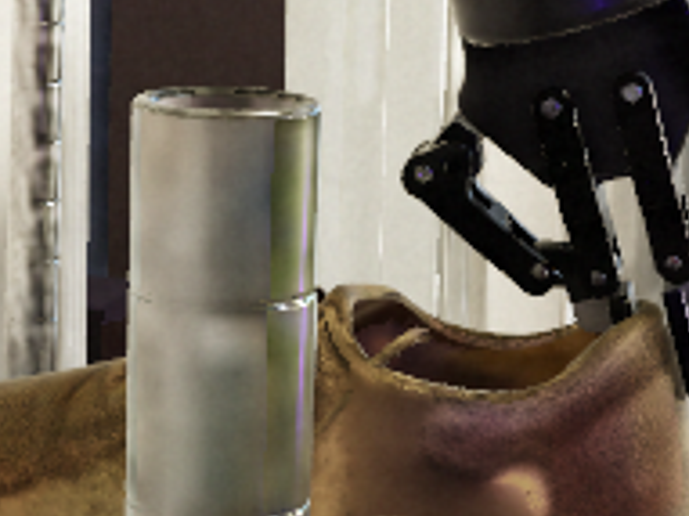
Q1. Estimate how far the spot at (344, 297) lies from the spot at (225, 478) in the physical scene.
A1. Around 632 millimetres.

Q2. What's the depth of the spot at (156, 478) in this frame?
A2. Around 368 millimetres.

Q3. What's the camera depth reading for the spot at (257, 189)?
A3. Around 360 millimetres.

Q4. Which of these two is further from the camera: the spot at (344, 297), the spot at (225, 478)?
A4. The spot at (344, 297).

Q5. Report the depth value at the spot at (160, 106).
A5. Around 361 millimetres.

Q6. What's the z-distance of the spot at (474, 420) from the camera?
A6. Around 973 millimetres.

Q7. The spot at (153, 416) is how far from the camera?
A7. Around 367 millimetres.

